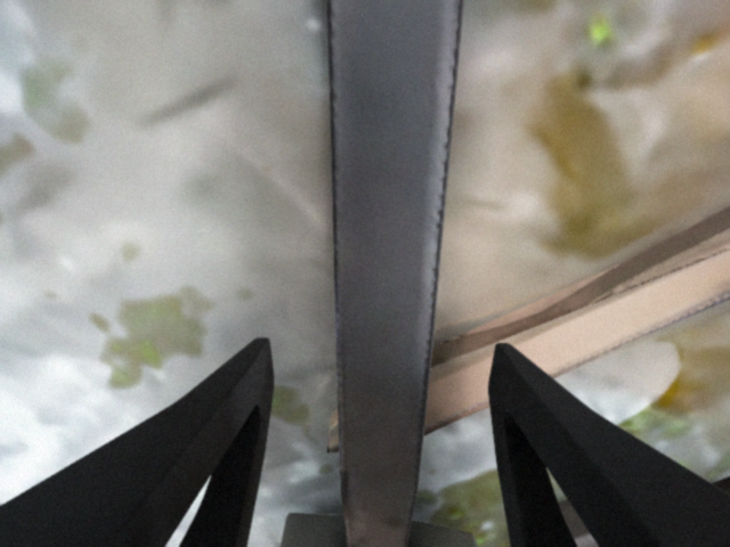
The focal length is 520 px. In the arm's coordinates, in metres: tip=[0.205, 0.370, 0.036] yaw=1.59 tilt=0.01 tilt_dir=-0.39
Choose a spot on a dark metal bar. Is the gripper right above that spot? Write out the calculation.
Dark metal bar: at (386, 39)
Where the gripper would land: (381, 300)
Error right in the image ≈ -0.001 m
Error up in the image ≈ 0.064 m
Image right, in the arm's axes = (cos(yaw), sin(yaw)) = (cos(1.59), sin(1.59)) = (-0.019, 1.000)
Image up, in the arm's axes = (-sin(yaw), cos(yaw)) = (-1.000, -0.019)
Move = error right × image right + error up × image up = -0.001 × (-0.019, 1.000) + 0.064 × (-1.000, -0.019) = (-0.064, -0.002) m
Target = tip + move = (0.205, 0.370) + (-0.064, -0.002) = (0.141, 0.368) m
Distance to move = √((-0.064)² + (-0.002)²) = 0.064 m
Lined up (within 0.02 m)? 0.064 ≥ 0.02, so no
